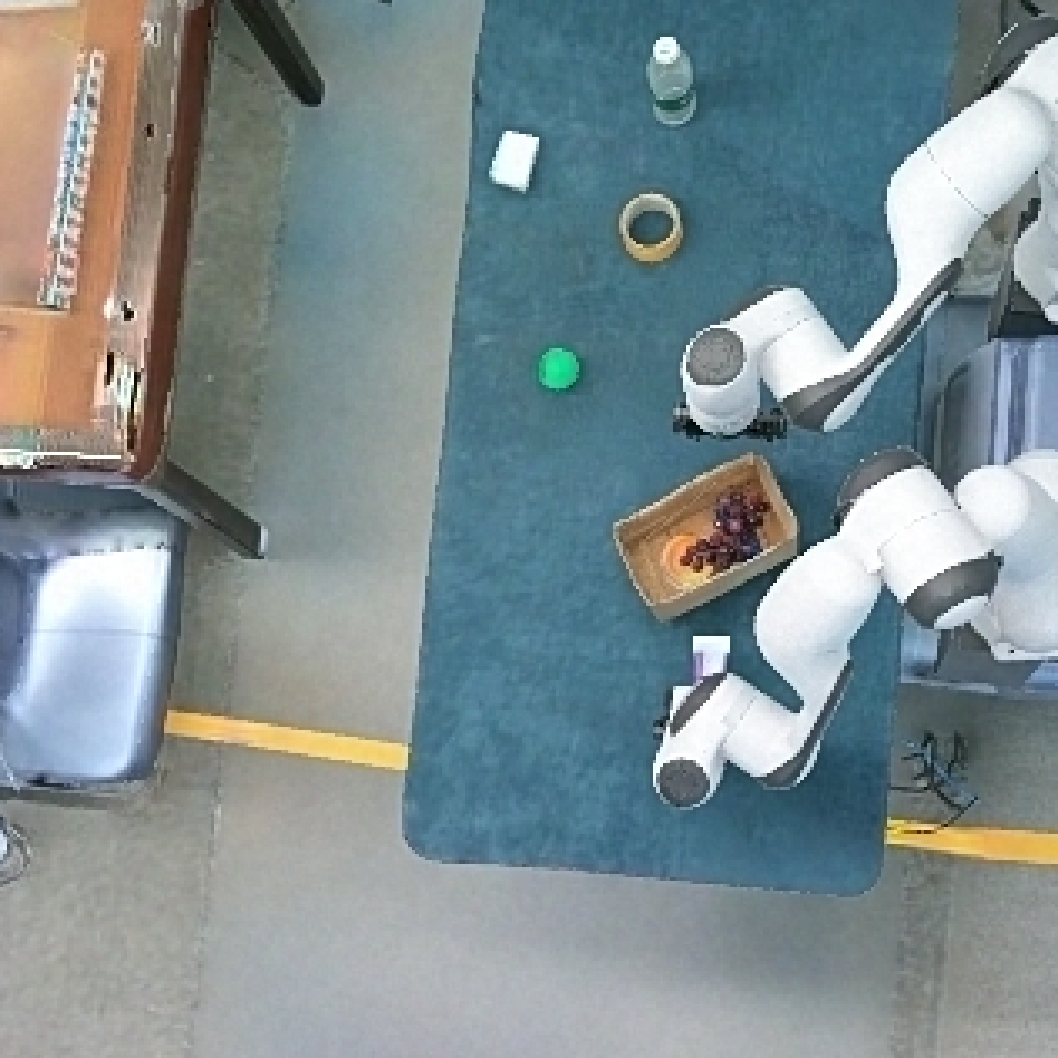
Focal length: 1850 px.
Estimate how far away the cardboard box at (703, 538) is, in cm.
268.8
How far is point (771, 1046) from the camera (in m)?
3.42
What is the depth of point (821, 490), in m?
2.75
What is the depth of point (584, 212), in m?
2.86
